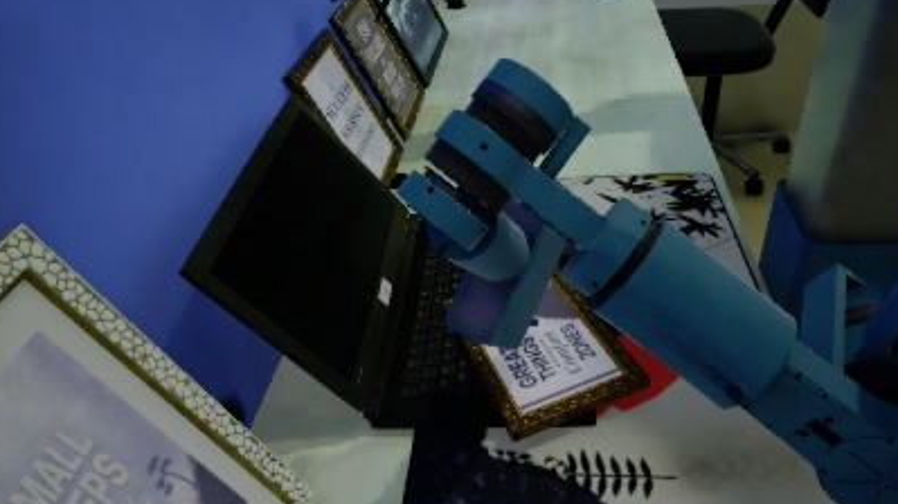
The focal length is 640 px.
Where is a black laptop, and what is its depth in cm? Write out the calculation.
Location: (316, 253)
Edge pixels: (234, 182), (479, 377)
Apparent span = √((479 - 234)² + (377 - 182)²) = 313 px
Real span ≈ 32.5 cm
Distance from the camera = focal length · real span / apparent span = 640 · 32.5 / 313 = 66.5 cm
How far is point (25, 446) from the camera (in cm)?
39.9
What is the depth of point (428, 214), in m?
0.350
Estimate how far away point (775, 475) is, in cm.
59.2
